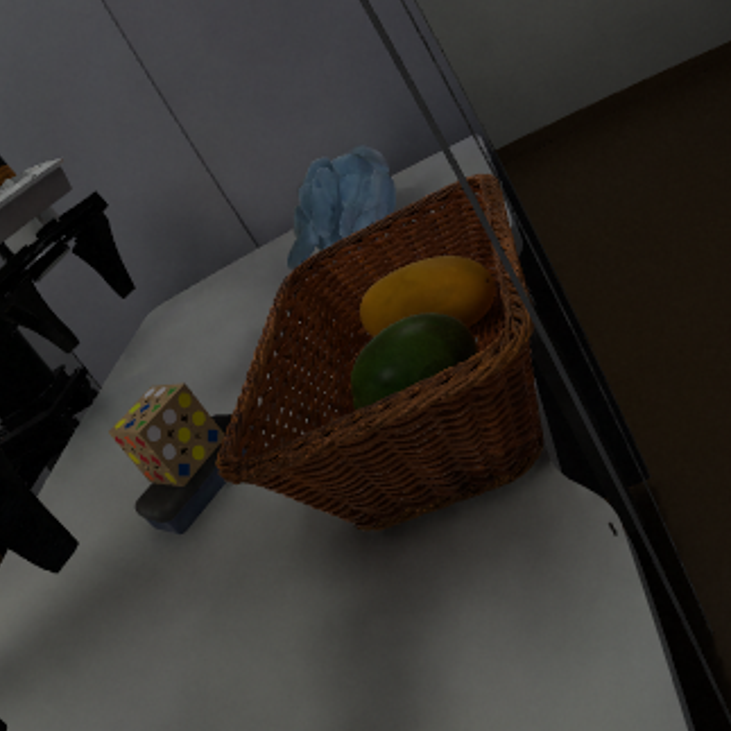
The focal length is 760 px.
Input: Of the wooden puzzle cube at x=173, y=446 and the spot at pixel x=725, y=648, which one is farther from the camera?
Output: The more distant is the spot at pixel x=725, y=648.
Input: Tell me how far into the scene the spot at pixel x=530, y=566 sits, measured from the camera.
Output: Looks like 13.9 inches.
Input: How far back from the lens is the spot at pixel x=315, y=539?
Output: Estimated at 18.4 inches.
Input: The spot at pixel x=93, y=433 — depth?
Output: Looks like 34.4 inches.
Input: How much farther away does the spot at pixel x=10, y=718 sit than the spot at pixel x=530, y=605?
Output: 5.8 inches.
